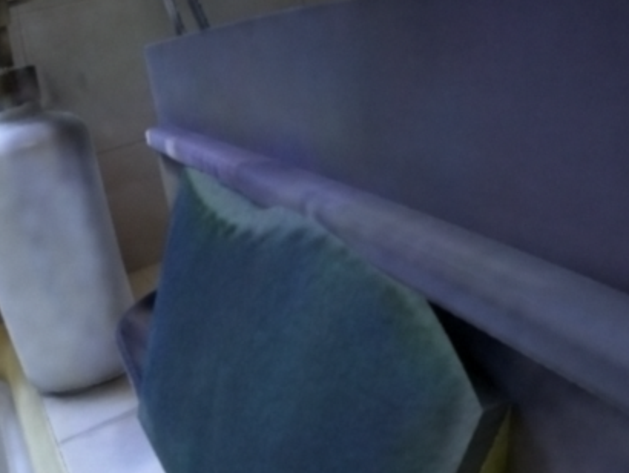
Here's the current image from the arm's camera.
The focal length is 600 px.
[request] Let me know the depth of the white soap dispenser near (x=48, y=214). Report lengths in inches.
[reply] approximately 10.3 in
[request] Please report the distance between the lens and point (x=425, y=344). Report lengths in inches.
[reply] approximately 2.9 in
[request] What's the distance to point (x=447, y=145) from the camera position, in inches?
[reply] approximately 2.9 in
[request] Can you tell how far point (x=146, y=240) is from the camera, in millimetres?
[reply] approximately 445 mm
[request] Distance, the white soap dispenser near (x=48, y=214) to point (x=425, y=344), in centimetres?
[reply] approximately 23.5 cm
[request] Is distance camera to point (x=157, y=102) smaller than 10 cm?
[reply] no
